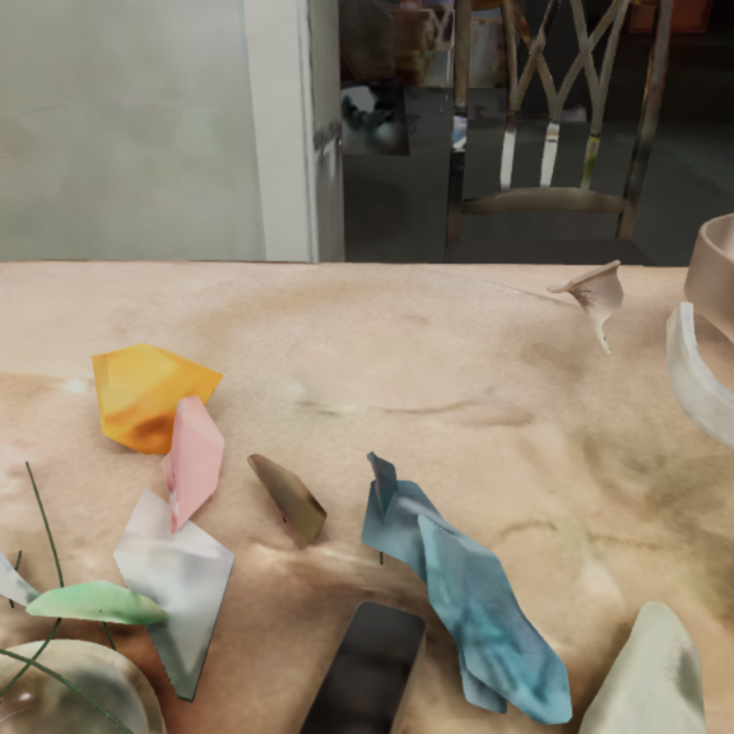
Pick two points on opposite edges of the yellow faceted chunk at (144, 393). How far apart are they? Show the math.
True size ≈ 4.7 cm
Opposite edges: (122, 443), (165, 349)
Size in the image = √((165 − 122)² + (443 − 349)²) = 103 px
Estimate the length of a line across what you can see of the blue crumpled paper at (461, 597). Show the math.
True size ≈ 8.8 cm
Opposite edges: (393, 495), (546, 724)
Size in the image = √((546 − 393)² + (724 − 495)²) = 275 px
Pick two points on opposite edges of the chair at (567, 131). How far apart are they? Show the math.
True size ≈ 38.8 cm
Opposite edges: (452, 127), (654, 135)
Size in the image = √((654 − 452)² + (135 − 127)²) = 202 px
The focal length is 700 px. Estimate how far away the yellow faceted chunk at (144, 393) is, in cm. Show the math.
Depth = focal length × true size ÷ size in the image = 700 × 4.7 ÷ 103 = 31.9 cm
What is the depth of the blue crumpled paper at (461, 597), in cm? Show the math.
Depth = focal length × true size ÷ size in the image = 700 × 8.8 ÷ 275 = 22.4 cm
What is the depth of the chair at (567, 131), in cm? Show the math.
Depth = focal length × true size ÷ size in the image = 700 × 38.8 ÷ 202 = 134.5 cm
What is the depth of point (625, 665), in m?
0.208
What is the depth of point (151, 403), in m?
0.306
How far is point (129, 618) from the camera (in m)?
0.227
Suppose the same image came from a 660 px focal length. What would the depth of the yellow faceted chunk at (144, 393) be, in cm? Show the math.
Depth = focal length × true size ÷ size in the image = 660 × 4.7 ÷ 103 = 30.1 cm
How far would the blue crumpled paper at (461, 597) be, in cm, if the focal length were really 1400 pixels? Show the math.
Depth = focal length × true size ÷ size in the image = 1400 × 8.8 ÷ 275 = 44.8 cm
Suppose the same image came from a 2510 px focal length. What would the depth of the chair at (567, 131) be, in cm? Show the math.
Depth = focal length × true size ÷ size in the image = 2510 × 38.8 ÷ 202 = 482.1 cm
